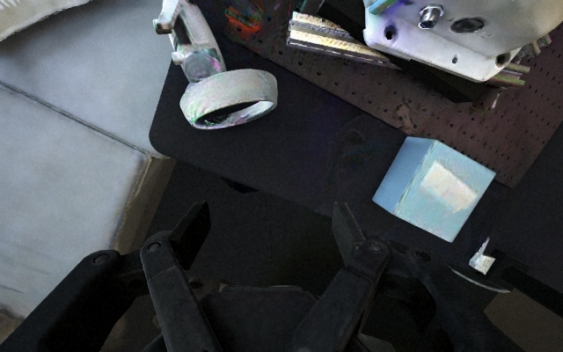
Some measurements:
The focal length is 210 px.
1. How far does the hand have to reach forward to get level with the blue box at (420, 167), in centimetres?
11.1 cm
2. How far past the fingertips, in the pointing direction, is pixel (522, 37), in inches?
3.3 in
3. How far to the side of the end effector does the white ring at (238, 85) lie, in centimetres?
left: 2.9 cm
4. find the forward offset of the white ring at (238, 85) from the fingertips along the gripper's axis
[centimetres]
6.3 cm
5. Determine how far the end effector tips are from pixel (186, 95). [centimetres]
12.3 cm
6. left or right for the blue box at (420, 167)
right
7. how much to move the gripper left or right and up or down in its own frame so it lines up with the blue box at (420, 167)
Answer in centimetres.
right: 18.0 cm; down: 1.9 cm
